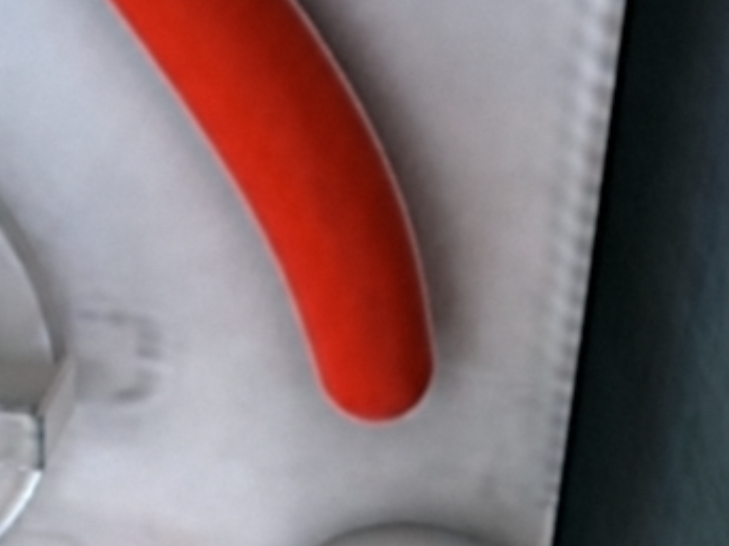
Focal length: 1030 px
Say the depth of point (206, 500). Close to 22.5 centimetres.
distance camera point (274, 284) Somewhere near 20.1 centimetres.
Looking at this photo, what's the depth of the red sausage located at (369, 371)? Estimated at 18.1 centimetres.
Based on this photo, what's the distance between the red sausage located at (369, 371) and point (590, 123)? Roughly 6.0 centimetres in a straight line.
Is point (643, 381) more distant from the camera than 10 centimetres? yes
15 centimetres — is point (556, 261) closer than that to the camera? no
